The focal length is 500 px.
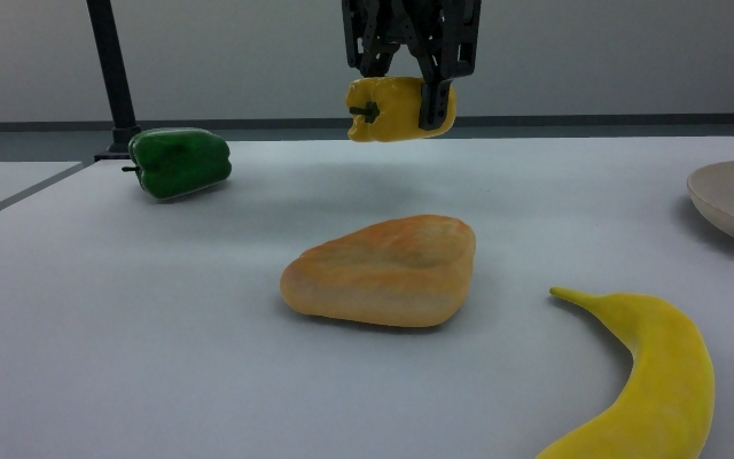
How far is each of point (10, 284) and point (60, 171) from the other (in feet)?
1.675

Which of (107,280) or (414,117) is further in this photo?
(414,117)

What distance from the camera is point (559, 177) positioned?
1.746 ft

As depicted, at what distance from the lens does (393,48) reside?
438mm

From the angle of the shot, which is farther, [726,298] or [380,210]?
[380,210]

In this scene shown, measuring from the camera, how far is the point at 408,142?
2.237ft

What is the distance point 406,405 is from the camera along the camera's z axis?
0.770ft

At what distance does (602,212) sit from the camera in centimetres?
44.0

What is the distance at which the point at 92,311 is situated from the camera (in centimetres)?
31.6

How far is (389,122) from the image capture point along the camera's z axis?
399 mm

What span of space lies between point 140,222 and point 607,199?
0.426m

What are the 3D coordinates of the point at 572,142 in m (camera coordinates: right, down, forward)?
(0.269, -0.113, 0.659)

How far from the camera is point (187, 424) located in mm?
228

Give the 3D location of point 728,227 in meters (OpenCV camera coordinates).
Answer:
(0.260, -0.001, 0.363)

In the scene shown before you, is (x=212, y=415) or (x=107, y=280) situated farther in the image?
(x=107, y=280)

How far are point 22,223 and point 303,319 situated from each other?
0.317 metres

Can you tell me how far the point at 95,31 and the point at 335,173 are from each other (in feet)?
1.117
